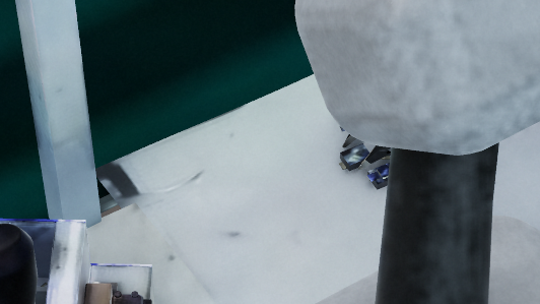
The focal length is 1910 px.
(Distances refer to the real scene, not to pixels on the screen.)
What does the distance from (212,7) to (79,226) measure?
46.3 centimetres

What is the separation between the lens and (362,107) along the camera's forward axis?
1.039 meters

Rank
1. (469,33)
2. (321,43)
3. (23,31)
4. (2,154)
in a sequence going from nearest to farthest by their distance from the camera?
(469,33), (321,43), (23,31), (2,154)

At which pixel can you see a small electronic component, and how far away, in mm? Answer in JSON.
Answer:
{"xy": [347, 159], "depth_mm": 1891}

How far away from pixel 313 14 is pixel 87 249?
69.0 cm

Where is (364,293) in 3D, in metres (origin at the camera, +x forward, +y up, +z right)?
(1.257, -0.093, 0.062)

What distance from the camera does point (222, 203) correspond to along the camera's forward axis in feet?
6.129

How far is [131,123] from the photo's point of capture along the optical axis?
6.418 feet

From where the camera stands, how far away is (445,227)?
111.5 cm

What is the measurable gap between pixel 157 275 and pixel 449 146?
84.0 cm

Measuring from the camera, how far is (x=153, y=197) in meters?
1.873

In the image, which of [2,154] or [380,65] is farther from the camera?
[2,154]

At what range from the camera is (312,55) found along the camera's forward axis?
106.8cm

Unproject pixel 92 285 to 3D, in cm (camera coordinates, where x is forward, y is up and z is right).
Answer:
(167.8, -11.7, -15.6)

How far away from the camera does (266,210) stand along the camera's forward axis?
6.111 feet

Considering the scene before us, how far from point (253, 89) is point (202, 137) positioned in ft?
0.313

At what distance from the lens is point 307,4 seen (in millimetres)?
1056

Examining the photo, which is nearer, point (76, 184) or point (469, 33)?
point (469, 33)
